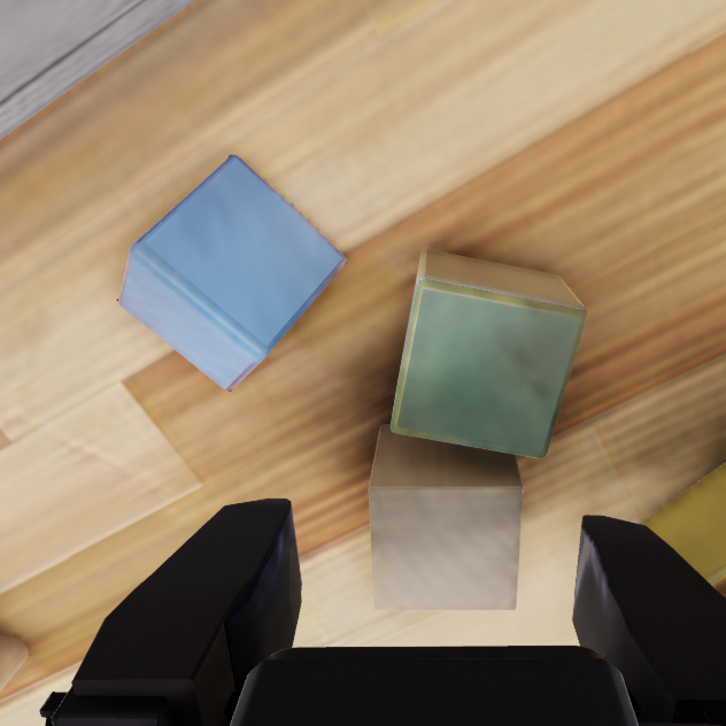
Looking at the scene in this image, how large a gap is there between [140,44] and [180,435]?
79 mm

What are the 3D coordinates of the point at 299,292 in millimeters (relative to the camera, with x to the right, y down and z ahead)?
(-12, -13, 132)

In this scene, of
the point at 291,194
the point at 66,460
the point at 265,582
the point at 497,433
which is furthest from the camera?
the point at 66,460

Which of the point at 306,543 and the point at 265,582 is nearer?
the point at 265,582

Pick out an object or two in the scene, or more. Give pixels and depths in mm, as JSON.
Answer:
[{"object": "green block", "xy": [484, 338], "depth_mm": 111}, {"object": "blue block", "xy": [264, 255], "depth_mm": 131}]

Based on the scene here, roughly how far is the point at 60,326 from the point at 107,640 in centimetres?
8.9

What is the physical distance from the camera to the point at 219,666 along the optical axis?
8.0 centimetres

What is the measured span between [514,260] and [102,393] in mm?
96

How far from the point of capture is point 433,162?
0.13m

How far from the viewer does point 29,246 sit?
0.15 meters

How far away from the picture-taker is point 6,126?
0.14 meters

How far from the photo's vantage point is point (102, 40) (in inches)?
4.82

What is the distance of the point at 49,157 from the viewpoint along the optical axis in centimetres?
14.0

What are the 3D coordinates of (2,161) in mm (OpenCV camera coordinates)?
(-69, -38, 142)

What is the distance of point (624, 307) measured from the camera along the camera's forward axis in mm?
136

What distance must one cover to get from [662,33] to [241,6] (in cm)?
7.6

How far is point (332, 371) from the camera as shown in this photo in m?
0.15
